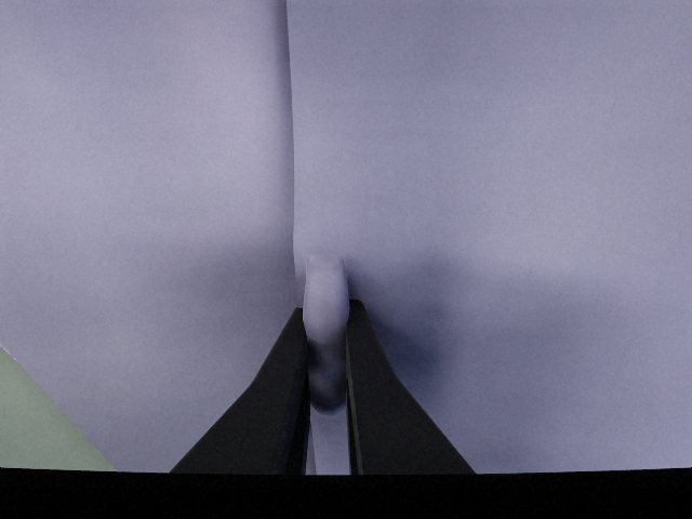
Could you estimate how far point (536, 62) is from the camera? 97 mm
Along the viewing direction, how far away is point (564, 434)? 161 mm
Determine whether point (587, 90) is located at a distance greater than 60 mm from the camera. Yep
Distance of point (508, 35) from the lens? 94 mm
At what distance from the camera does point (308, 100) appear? 102 mm
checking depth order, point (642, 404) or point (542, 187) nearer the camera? Point (542, 187)
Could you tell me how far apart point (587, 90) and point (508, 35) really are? 17 mm
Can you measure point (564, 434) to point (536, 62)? 106 mm
